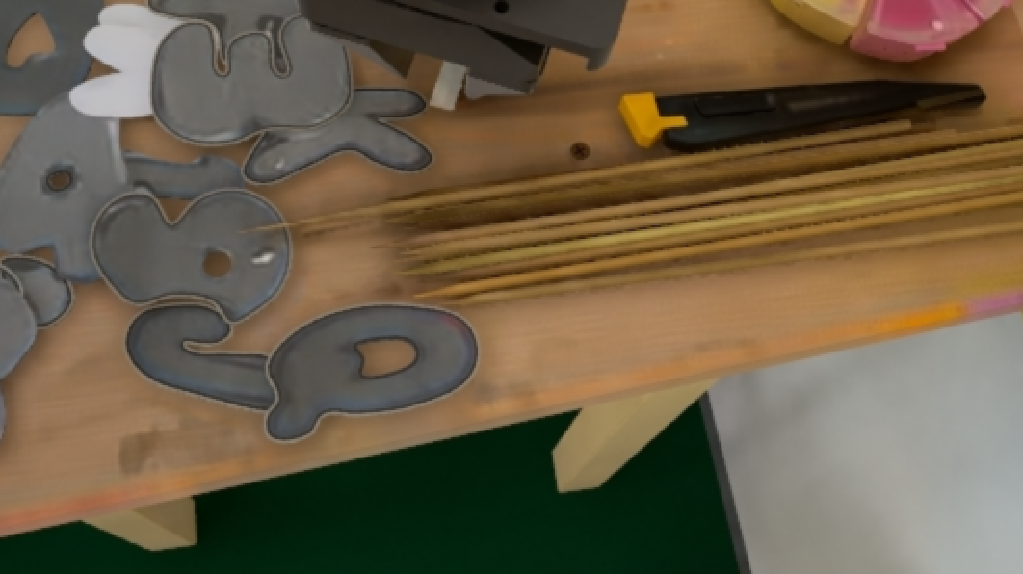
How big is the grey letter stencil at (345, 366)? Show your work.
True size: about 6.5 cm
Endpoints: (273, 387), (475, 331)
Size in pixels = sqrt((475 - 273)^2 + (387 - 331)^2) = 210 px
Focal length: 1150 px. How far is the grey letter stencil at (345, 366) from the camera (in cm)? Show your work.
Depth = focal length * true size / size in pixels = 1150 * 6.5 / 210 = 35.6 cm
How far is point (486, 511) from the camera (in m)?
1.06
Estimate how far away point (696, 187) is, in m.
0.40
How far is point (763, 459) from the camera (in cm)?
99.7
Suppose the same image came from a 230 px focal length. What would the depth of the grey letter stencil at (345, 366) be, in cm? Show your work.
Depth = focal length * true size / size in pixels = 230 * 6.5 / 210 = 7.1 cm
